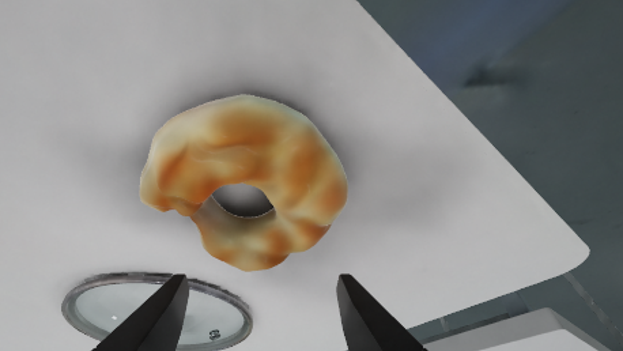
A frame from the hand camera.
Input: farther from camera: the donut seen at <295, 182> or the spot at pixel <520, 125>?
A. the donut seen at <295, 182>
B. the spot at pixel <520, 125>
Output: B. the spot at pixel <520, 125>
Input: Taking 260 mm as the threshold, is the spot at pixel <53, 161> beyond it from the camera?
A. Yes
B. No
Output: B. No
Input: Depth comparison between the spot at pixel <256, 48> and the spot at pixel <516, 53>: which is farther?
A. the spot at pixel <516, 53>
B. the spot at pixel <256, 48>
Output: A. the spot at pixel <516, 53>
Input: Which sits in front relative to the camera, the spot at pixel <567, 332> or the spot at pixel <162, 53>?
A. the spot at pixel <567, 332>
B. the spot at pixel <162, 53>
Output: B. the spot at pixel <162, 53>
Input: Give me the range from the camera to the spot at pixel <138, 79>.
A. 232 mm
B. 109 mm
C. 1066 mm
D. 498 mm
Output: B. 109 mm
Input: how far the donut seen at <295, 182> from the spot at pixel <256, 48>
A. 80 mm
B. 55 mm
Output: B. 55 mm
